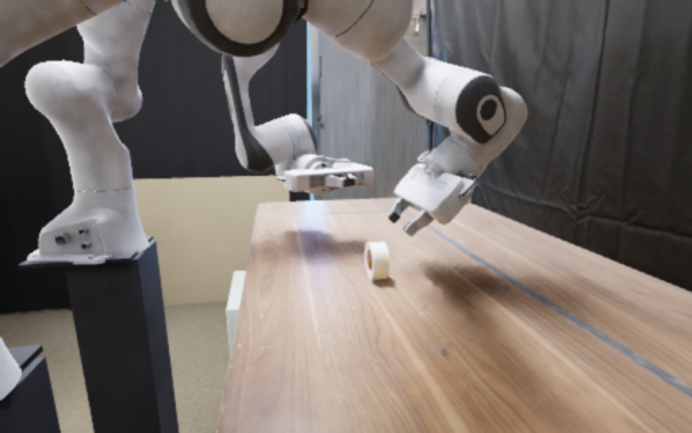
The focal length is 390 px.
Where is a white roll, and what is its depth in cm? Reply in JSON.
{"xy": [373, 249], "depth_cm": 68.2}
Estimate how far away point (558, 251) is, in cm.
86.1
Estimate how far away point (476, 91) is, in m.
0.580
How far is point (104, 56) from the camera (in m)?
0.780
